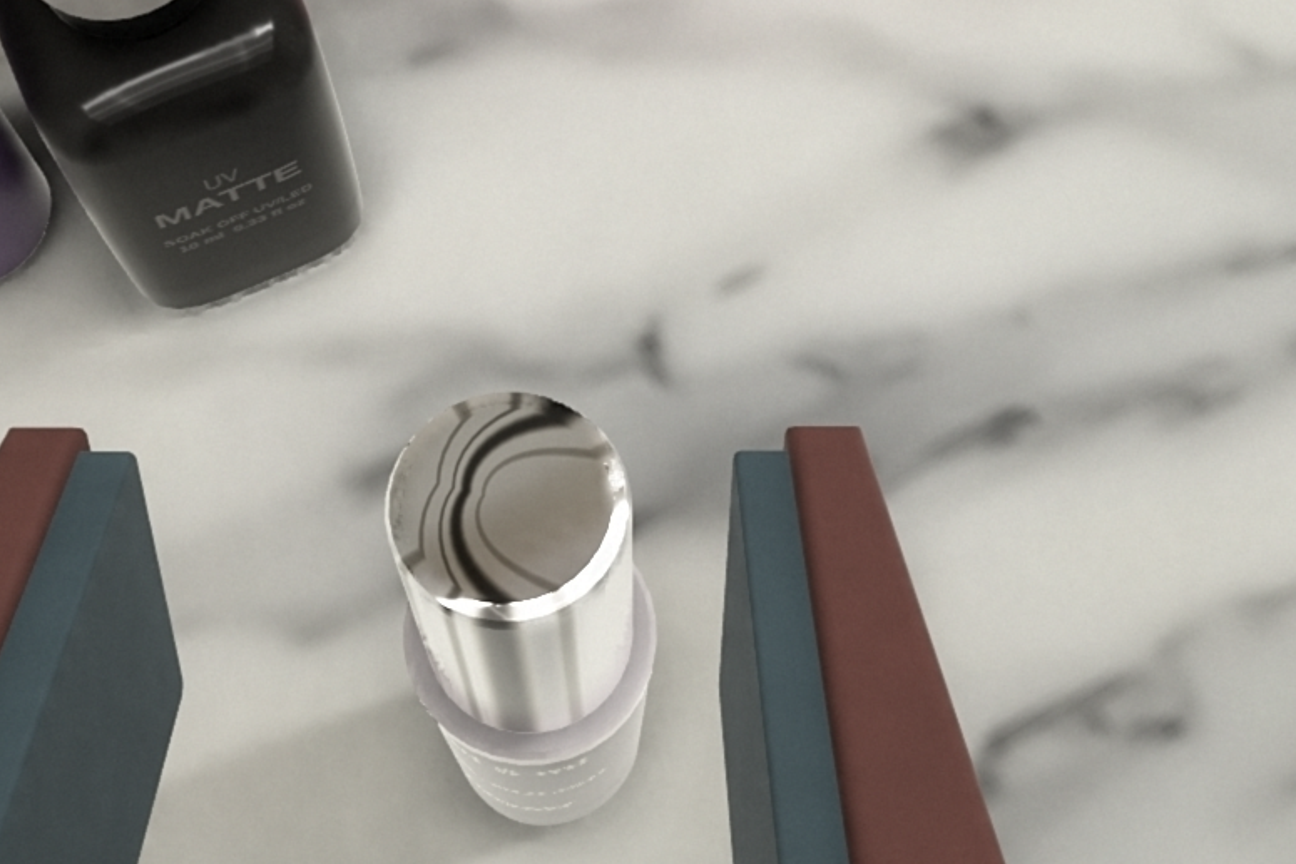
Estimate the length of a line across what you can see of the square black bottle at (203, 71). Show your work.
Real span ≈ 2.8 cm
Edges: (41, 137), (314, 28)
Apparent span = sqrt((314 - 41)^2 + (137 - 28)^2) = 294 px
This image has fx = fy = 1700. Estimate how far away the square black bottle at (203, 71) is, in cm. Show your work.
Distance from the camera = focal length * real span / apparent span = 1700 * 2.8 / 294 = 16.2 cm
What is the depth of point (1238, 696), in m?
0.186
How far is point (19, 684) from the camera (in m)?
0.081
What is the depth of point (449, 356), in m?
0.199
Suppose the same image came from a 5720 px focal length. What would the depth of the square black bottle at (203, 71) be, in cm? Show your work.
Distance from the camera = focal length * real span / apparent span = 5720 * 2.8 / 294 = 54.5 cm
